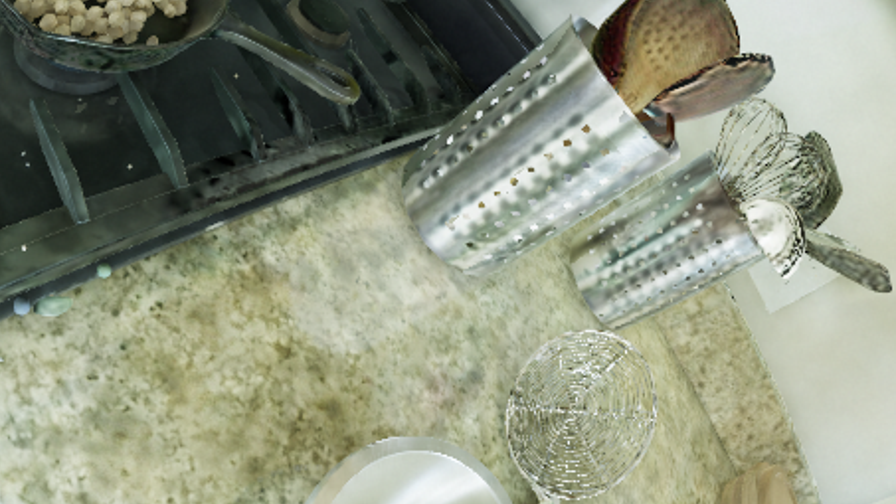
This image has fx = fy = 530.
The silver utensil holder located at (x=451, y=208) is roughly 0.11 m across.
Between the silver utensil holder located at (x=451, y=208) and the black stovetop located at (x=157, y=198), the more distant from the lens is the silver utensil holder.
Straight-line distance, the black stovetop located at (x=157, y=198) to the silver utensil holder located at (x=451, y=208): 0.20 m.
